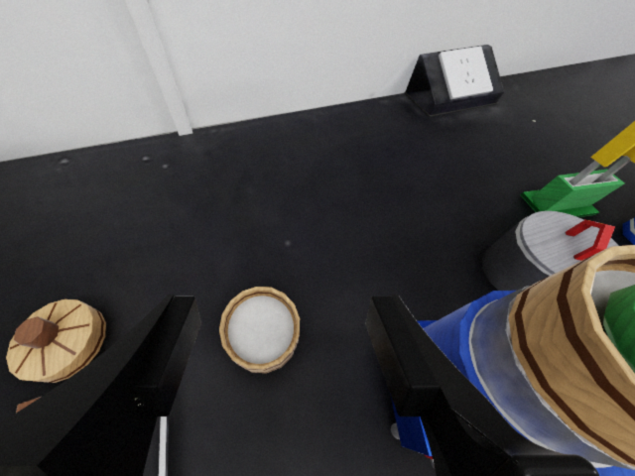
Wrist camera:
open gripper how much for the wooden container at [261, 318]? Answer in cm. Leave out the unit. 7.2
